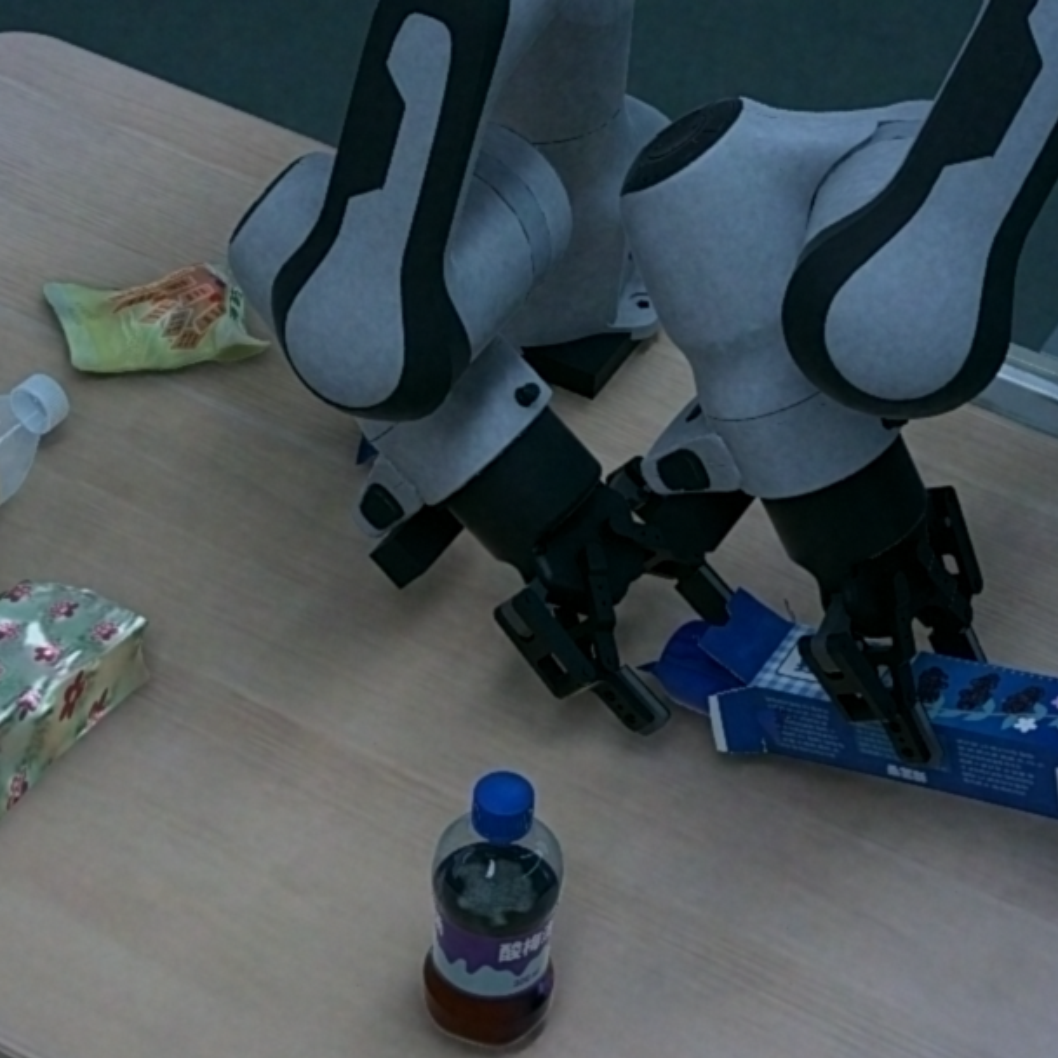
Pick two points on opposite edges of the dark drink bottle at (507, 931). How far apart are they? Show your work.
Physical span ≈ 5.4 cm
Opposite edges: (435, 925), (549, 935)
Span in the image = √((549 - 435)² + (935 - 925)²) = 114 px
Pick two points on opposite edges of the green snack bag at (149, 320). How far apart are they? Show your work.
Physical span ≈ 10.6 cm
Opposite edges: (64, 332), (243, 307)
Span in the image = √((243 - 64)² + (332 - 307)²) = 181 px
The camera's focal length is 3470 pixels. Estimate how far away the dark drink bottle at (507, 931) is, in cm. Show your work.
Distance from the camera = focal length × physical span / span in the image = 3470 × 5.4 / 114 = 164.4 cm
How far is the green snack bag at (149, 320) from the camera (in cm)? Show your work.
Distance from the camera = focal length × physical span / span in the image = 3470 × 10.6 / 181 = 203.2 cm
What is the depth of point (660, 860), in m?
1.772
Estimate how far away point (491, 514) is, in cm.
178.8
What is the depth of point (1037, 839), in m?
1.792
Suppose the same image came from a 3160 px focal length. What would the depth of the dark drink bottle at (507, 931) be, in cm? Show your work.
Distance from the camera = focal length × physical span / span in the image = 3160 × 5.4 / 114 = 149.7 cm
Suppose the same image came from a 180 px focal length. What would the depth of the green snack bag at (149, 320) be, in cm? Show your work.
Distance from the camera = focal length × physical span / span in the image = 180 × 10.6 / 181 = 10.5 cm
